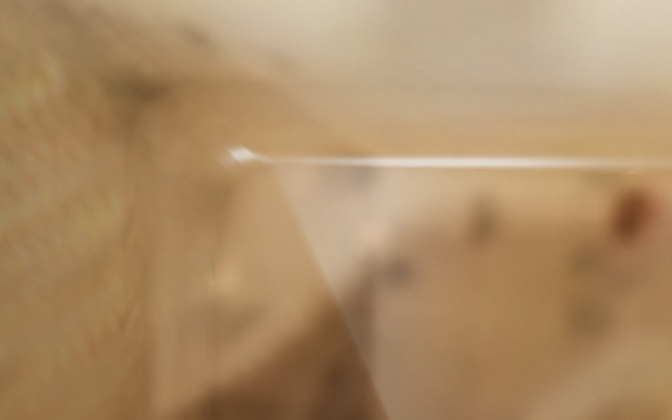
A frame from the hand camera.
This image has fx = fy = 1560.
**Question:** From where this photo was taken, how far away is the spot at pixel [220, 330] in centimetres?
**Answer:** approx. 12.9 cm

**Question:** From this vantage point, how far off is the spot at pixel [78, 287] in centimetres?
**Answer:** approx. 12.0 cm

**Question:** I'm wondering how far the spot at pixel [45, 172] is from the spot at pixel [220, 330]. (Unit: centimetres)
**Answer:** approx. 2.1 cm

**Question:** distance camera the spot at pixel [307, 268]
(Unit: centimetres)
**Answer:** approx. 12.8 cm

**Question:** Does the gap between the lens and the spot at pixel [45, 172] exceed 20 cm? Reply YES or NO.
**Answer:** NO

